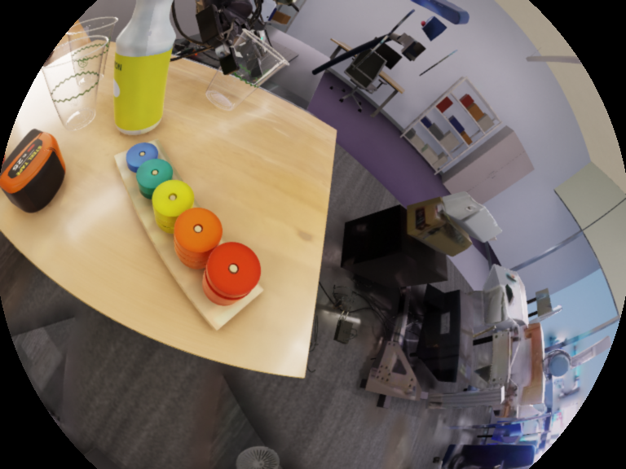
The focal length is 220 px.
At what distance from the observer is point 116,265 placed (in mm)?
137

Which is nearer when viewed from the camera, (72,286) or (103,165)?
(72,286)

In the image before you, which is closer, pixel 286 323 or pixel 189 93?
pixel 286 323

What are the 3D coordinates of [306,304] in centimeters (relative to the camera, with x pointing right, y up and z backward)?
(-0.7, -7.4, -22.3)

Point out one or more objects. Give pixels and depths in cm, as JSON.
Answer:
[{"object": "spray bottle", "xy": [150, 72], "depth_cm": 13.5}, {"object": "orange disc", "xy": [207, 234], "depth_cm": 14.7}, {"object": "red disc", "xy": [248, 260], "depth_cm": 14.5}, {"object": "yellow disc", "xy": [160, 204], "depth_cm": 14.5}]

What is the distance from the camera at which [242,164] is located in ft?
0.86

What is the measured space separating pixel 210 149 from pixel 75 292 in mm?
225

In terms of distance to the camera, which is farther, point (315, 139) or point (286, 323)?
point (315, 139)

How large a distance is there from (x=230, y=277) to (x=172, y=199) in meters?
0.09

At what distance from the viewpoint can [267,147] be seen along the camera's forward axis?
0.30 meters

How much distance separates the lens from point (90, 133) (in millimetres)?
154

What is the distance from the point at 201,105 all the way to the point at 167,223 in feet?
0.75

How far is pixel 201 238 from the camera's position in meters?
0.14

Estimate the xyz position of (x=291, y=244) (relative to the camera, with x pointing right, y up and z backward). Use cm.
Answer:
(-2.4, -1.2, -24.7)

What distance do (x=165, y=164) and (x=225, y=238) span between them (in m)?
0.10

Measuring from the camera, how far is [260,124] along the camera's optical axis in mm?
316

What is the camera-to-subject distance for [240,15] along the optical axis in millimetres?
201

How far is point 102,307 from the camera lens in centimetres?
11.6
